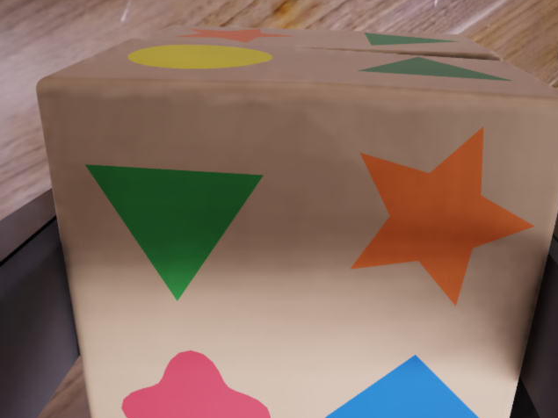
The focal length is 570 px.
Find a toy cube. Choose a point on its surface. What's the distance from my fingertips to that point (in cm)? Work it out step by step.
Where the fingertips would meet: at (310, 250), depth ≈ 7.5 cm
Toy cube: at (398, 282), depth ≈ 5.8 cm
Forward = object depth - fingertip depth = 5.8 - 7.5 = -1.7 cm
Right of the fingertips ≈ 1.0 cm
Down from the fingertips ≈ 0.2 cm
Straight-line distance = sqrt(forward^2 + right^2 + down^2) = sqrt((-1.7)^2 + 1.0^2 + 0.2^2) = 2.0 cm
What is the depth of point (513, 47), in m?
0.413
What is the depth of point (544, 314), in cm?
5.9
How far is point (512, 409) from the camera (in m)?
0.521
